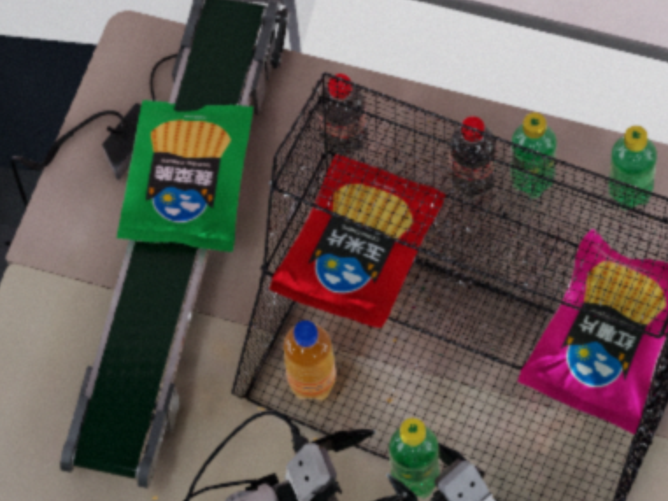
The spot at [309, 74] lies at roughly 3.79 m from the camera.
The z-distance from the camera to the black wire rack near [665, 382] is 3.42 m.
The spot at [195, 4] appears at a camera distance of 3.75 m.
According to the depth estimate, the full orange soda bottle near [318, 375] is 3.50 m from the camera.
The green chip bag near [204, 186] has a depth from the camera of 3.61 m.
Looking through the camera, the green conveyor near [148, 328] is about 3.55 m away.
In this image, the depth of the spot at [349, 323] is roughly 3.63 m.
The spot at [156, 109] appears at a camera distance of 3.69 m.
